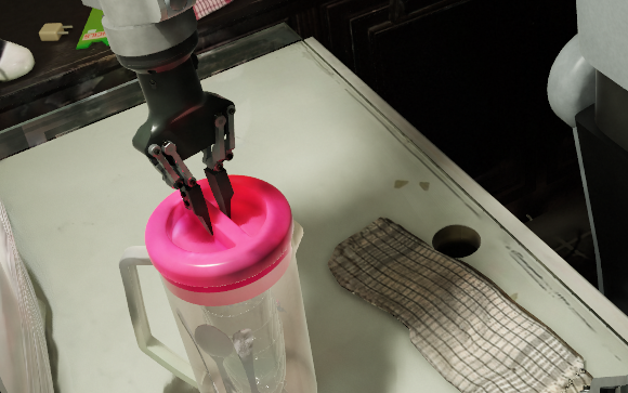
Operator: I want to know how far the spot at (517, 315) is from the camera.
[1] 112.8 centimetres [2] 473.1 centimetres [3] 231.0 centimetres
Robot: [1]
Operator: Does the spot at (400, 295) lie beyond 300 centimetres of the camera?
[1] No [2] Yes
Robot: [1]
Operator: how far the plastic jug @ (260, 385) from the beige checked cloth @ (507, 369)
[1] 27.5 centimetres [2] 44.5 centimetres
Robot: [1]
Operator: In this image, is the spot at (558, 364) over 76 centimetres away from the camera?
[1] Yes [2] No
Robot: [1]
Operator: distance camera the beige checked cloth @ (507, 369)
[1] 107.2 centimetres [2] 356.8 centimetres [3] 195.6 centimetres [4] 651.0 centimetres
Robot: [1]
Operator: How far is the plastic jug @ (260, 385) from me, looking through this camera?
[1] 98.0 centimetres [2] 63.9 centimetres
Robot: [1]
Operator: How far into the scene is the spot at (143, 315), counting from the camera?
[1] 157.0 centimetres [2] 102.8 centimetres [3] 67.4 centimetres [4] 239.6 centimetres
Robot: [2]
